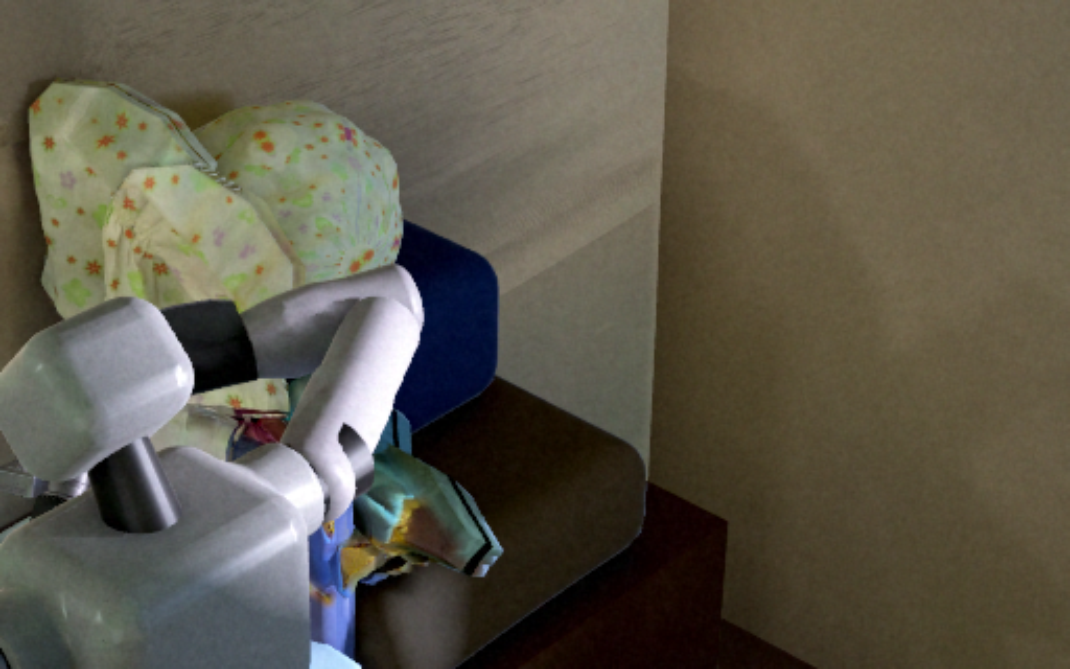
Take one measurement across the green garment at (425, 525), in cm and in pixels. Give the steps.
Physical span ~ 11.4 cm
Endpoints: (408, 562), (450, 476)
Span in the image = sqrt((450 - 408)**2 + (562 - 476)**2) = 96 px
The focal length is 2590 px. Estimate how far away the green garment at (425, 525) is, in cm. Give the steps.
Distance = focal length * physical span / span in the image = 2590 * 11.4 / 96 = 307.6 cm
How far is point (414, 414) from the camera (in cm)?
322.0
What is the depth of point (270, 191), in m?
3.01
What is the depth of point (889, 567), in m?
4.03
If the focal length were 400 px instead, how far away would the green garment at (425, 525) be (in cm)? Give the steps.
Distance = focal length * physical span / span in the image = 400 * 11.4 / 96 = 47.5 cm
